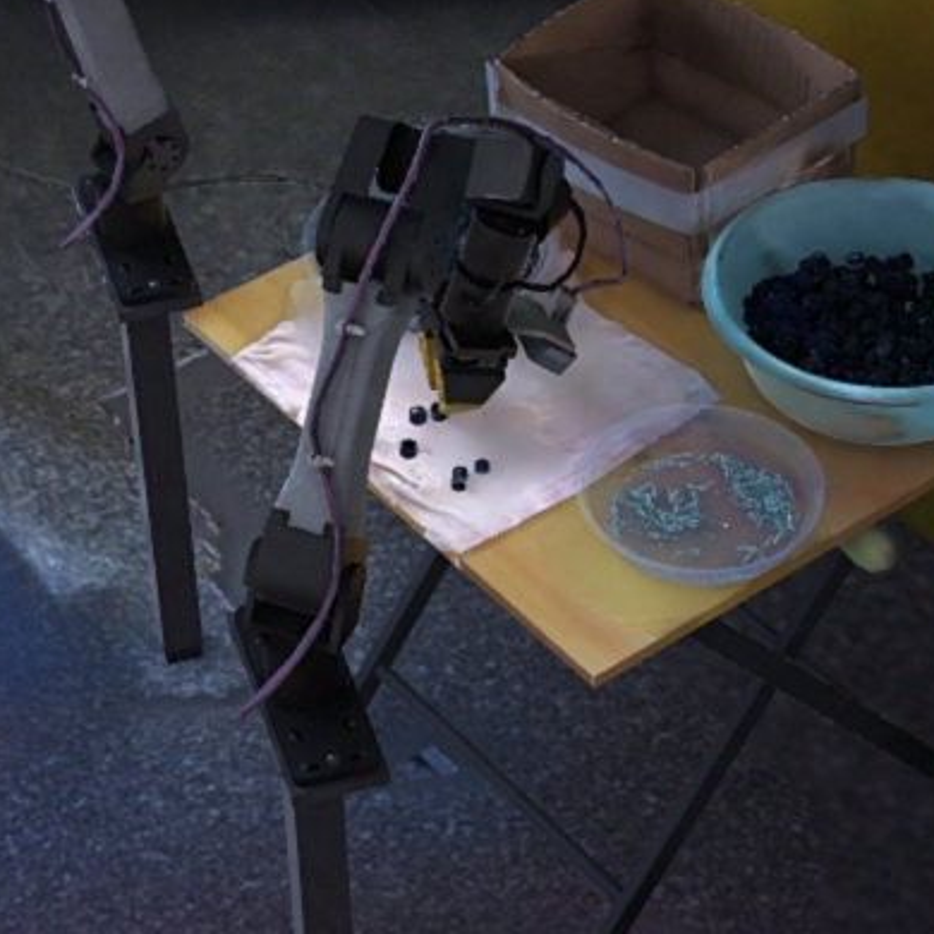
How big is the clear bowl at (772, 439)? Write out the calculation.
Physical span: about 20.9 cm
Edge pixels: (577, 495), (828, 495)
Span in pixels = 828 - 577 = 251 px
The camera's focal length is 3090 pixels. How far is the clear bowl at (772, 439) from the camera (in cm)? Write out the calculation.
Depth = focal length * physical span / span in pixels = 3090 * 20.9 / 251 = 257.3 cm
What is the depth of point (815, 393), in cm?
260.5
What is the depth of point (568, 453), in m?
2.687
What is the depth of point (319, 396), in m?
2.356
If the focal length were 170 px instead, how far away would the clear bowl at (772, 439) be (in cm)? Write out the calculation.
Depth = focal length * physical span / span in pixels = 170 * 20.9 / 251 = 14.2 cm
